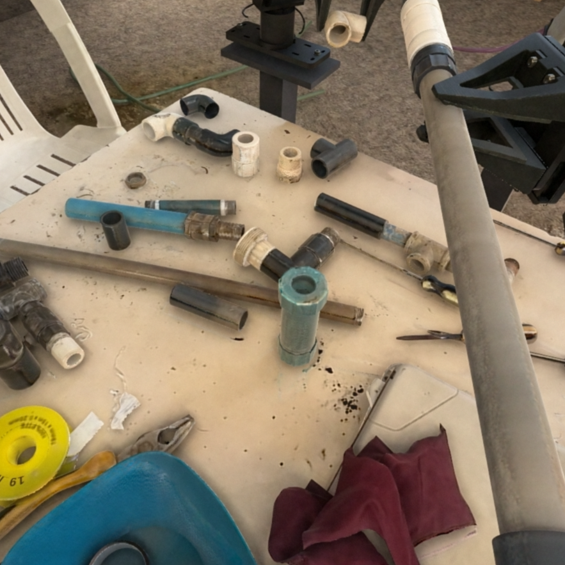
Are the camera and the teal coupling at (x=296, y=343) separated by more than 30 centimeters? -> Yep
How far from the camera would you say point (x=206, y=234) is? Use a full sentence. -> The range from the camera to point (x=206, y=234) is 59.9 centimeters.
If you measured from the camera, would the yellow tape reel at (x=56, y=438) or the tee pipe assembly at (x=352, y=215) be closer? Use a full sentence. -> Of the yellow tape reel at (x=56, y=438) and the tee pipe assembly at (x=352, y=215), the shallower in depth is the yellow tape reel.
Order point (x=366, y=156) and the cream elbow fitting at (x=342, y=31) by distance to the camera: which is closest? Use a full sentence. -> When point (x=366, y=156) and the cream elbow fitting at (x=342, y=31) are compared by distance to the camera, the closer is the cream elbow fitting at (x=342, y=31).
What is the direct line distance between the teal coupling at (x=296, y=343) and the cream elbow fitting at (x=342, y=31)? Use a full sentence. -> The teal coupling at (x=296, y=343) and the cream elbow fitting at (x=342, y=31) sit about 36.8 centimeters from each other.
